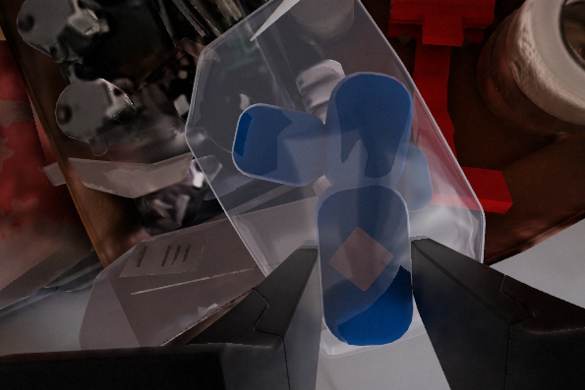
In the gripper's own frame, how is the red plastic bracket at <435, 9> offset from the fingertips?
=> Right by 5.5 cm / up by 8.5 cm / forward by 12.4 cm.
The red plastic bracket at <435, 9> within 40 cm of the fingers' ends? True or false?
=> True.
